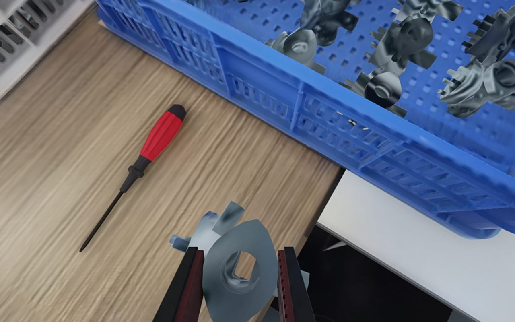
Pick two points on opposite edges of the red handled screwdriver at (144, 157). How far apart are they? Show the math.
True size ≈ 19.9 cm
Opposite edges: (80, 248), (182, 106)
Size in pixels = sqrt((182 - 80)^2 + (248 - 106)^2) = 175 px
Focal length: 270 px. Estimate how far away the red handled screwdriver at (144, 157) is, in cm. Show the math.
Distance from the camera = focal length * true size / size in pixels = 270 * 19.9 / 175 = 30.7 cm
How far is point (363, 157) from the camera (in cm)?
29.9
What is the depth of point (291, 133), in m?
0.34
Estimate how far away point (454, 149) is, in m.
0.19
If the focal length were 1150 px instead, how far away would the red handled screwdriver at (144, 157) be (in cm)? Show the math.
Distance from the camera = focal length * true size / size in pixels = 1150 * 19.9 / 175 = 130.8 cm
